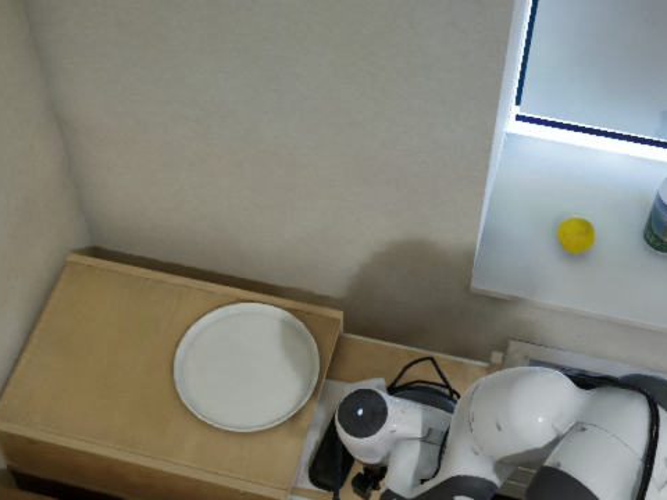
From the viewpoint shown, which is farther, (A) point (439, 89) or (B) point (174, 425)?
(B) point (174, 425)

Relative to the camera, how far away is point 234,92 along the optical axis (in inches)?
76.52

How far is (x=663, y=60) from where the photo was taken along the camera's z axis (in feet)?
7.14

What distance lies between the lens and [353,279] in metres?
2.29

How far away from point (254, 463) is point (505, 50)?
2.704 ft

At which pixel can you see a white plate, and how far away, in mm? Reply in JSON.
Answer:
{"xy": [275, 365], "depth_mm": 2132}

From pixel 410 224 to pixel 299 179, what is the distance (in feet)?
0.70

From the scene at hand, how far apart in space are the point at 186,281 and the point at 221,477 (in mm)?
415

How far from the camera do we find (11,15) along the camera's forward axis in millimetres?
1879

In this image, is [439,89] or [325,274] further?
[325,274]

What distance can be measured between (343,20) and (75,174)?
0.74m

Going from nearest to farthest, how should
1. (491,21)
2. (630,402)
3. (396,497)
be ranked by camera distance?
(630,402) < (396,497) < (491,21)

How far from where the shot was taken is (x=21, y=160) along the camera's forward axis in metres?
2.02

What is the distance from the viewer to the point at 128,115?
6.780 ft

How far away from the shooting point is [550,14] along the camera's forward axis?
85.05 inches

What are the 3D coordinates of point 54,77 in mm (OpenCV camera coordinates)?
(-483, -300, 2033)

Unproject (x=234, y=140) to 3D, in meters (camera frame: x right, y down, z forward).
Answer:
(-0.173, -0.190, 2.046)

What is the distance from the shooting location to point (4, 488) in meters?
2.06
